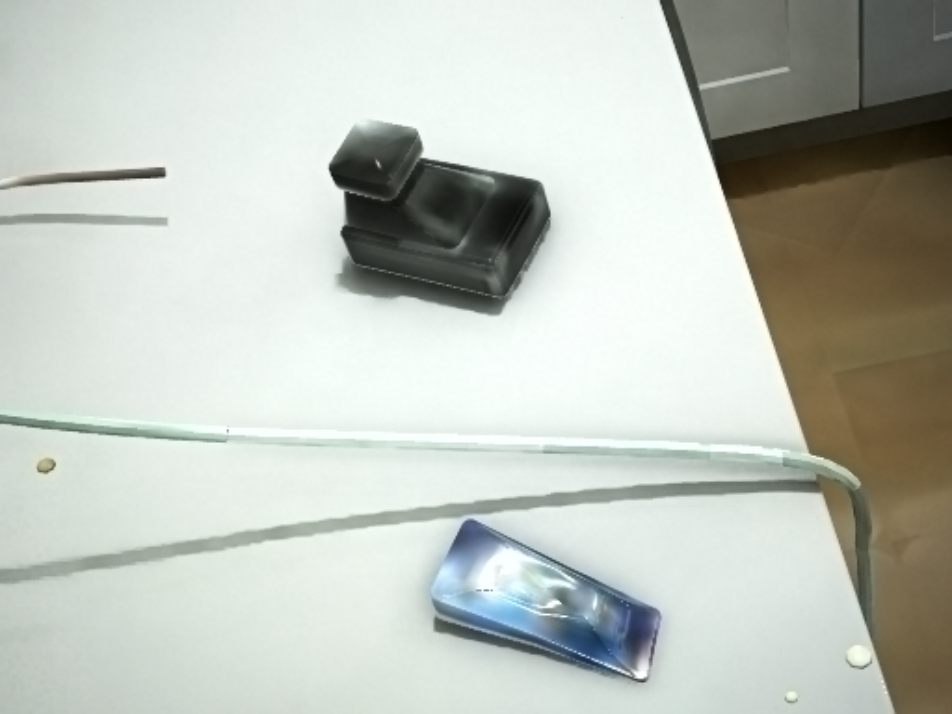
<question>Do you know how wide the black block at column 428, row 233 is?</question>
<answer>~64 mm</answer>
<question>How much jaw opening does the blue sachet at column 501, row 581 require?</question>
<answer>~37 mm</answer>
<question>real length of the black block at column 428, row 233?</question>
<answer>~107 mm</answer>
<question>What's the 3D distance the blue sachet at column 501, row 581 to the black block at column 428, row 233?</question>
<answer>~204 mm</answer>
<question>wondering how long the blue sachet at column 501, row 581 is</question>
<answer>~103 mm</answer>
